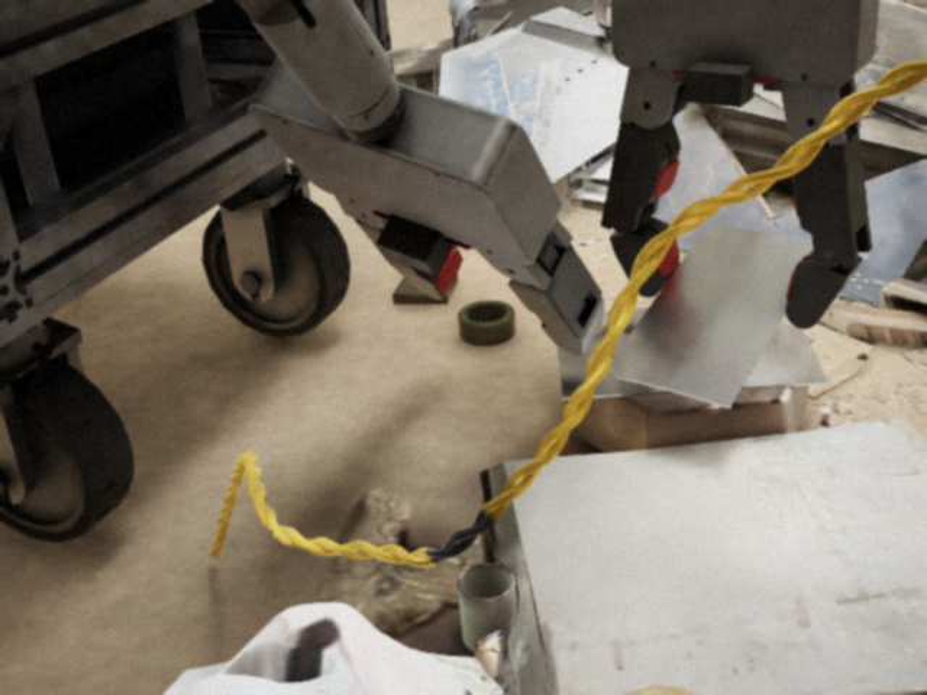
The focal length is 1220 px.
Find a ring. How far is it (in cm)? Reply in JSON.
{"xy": [493, 330], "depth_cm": 111.4}
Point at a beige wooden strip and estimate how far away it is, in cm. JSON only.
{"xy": [861, 317], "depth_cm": 108.3}
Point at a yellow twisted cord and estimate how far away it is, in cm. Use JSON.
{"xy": [720, 200], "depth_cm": 43.8}
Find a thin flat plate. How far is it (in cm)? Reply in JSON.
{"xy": [713, 316], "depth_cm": 90.8}
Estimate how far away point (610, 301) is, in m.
1.185
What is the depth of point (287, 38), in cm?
60.1
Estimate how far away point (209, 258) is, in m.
1.131
